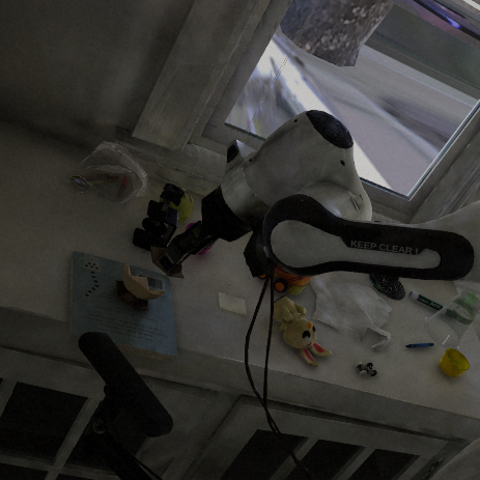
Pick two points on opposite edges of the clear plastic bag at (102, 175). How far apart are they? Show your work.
Physical span ≈ 9.9 cm
Opposite edges: (87, 156), (123, 202)
Apparent span = √((123 - 87)² + (202 - 156)²) = 58 px
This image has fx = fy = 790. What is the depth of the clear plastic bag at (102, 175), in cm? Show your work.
Distance from the camera = focal length · physical span / apparent span = 790 · 9.9 / 58 = 134.8 cm
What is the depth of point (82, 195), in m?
1.366
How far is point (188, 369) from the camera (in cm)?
126.4
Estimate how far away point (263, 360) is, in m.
1.311
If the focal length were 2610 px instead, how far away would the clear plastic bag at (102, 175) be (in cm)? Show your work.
Distance from the camera = focal length · physical span / apparent span = 2610 · 9.9 / 58 = 445.5 cm
